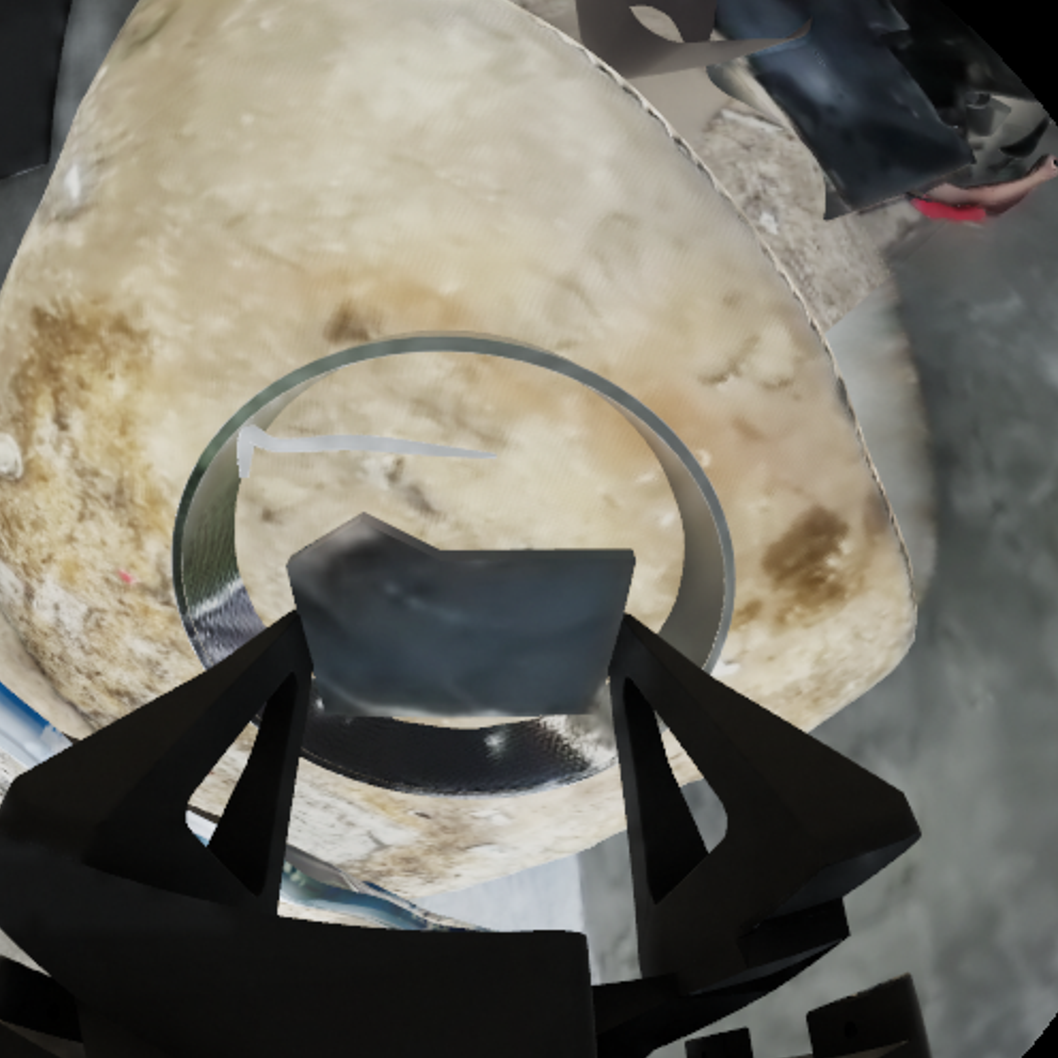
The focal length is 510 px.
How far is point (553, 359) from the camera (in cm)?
9.9
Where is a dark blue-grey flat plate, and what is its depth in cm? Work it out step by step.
Location: (387, 617)
Opposite edges: (296, 606), (614, 650)
Apparent size = √((614 - 296)² + (650 - 606)²) = 321 px
True size ≈ 7.2 cm
Depth = focal length · true size / apparent size = 510 · 7.2 / 321 = 11.4 cm
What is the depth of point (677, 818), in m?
0.090
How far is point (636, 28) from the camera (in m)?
0.176
